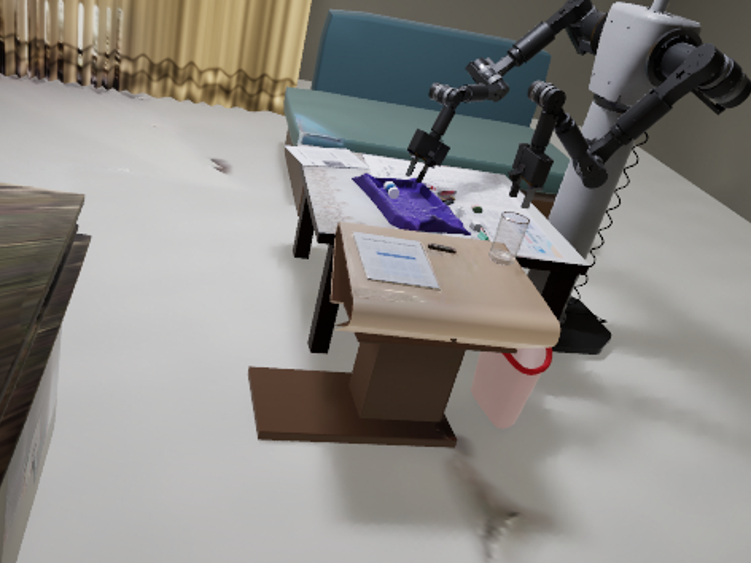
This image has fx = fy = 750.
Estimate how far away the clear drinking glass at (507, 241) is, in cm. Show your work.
Real size ≈ 15.1 cm
Edges: (500, 263), (517, 213)
Apparent size = √((517 − 500)² + (263 − 213)²) = 53 px
Depth = focal length × real size / apparent size = 750 × 15.1 / 53 = 213.7 cm
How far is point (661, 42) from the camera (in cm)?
222.9
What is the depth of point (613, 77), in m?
2.393
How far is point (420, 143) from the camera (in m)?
2.507
